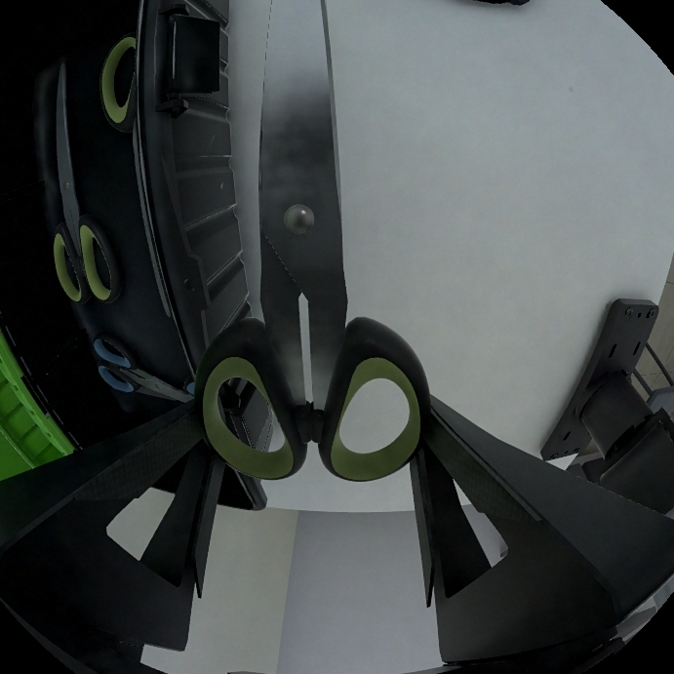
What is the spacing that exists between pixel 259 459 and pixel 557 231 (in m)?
0.208

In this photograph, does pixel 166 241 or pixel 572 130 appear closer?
pixel 166 241

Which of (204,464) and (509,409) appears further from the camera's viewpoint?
(509,409)

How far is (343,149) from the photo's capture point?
13.4 cm

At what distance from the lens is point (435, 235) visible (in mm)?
157

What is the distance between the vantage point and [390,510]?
349mm

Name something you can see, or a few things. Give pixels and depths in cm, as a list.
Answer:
- green handled scissors (294, 133): 4.0 cm

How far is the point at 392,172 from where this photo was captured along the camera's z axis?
139 millimetres

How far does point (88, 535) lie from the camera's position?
0.090 feet

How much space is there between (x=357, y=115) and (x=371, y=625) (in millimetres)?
1849

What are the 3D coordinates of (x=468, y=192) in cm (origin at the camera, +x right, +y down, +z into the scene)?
(7.5, -8.1, 14.1)

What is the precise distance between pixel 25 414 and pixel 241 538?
2.411 ft

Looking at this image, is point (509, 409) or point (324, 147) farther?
point (509, 409)

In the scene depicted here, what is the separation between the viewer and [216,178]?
0.119 metres

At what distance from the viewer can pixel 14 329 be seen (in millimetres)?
127

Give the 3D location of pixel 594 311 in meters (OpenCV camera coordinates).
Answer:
(0.207, -0.020, 0.172)

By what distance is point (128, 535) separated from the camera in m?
0.270

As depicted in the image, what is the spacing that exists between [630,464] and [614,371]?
99 mm
